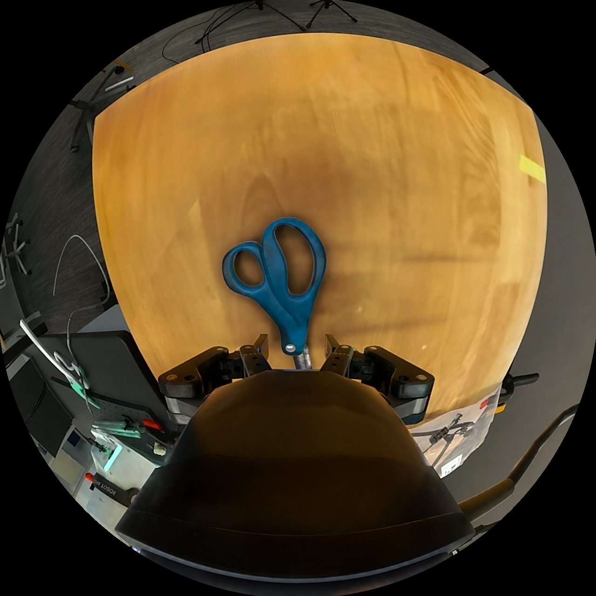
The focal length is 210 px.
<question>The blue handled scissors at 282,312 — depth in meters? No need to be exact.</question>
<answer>0.17 meters</answer>
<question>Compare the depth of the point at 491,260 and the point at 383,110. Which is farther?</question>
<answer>the point at 491,260</answer>
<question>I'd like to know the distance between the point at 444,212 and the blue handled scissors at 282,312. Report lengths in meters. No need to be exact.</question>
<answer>0.17 meters</answer>
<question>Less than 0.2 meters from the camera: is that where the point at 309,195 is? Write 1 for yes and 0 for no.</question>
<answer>1</answer>
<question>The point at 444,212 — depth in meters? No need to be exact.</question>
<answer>0.15 meters</answer>
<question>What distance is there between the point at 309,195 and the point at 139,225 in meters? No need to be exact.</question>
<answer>0.16 meters</answer>
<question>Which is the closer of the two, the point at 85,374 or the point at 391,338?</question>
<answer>the point at 391,338</answer>
